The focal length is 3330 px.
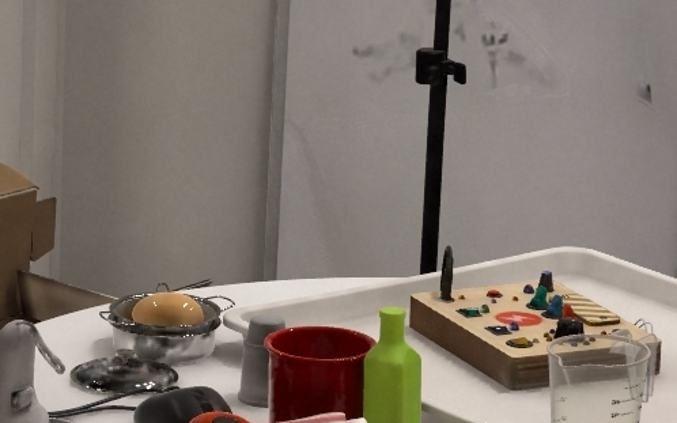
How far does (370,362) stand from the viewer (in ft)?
8.646

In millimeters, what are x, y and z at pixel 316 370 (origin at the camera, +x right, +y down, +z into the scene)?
(-18, 126, 2638)

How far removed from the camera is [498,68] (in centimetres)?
457.5

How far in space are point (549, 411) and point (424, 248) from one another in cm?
81.7

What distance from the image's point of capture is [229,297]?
306.8cm

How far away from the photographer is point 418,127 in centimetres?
462.6

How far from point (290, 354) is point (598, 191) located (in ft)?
6.229

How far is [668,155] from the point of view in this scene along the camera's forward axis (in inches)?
178.06

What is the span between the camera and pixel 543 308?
2.953 meters

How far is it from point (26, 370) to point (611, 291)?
29.89 inches

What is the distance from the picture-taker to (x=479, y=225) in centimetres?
462.4

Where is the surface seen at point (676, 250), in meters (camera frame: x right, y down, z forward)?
(0.461, 0.054, 4.543)

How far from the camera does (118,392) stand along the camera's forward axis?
2776 millimetres

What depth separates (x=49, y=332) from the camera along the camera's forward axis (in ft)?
9.642

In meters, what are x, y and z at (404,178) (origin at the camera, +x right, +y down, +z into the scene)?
(0.092, -0.045, 4.646)
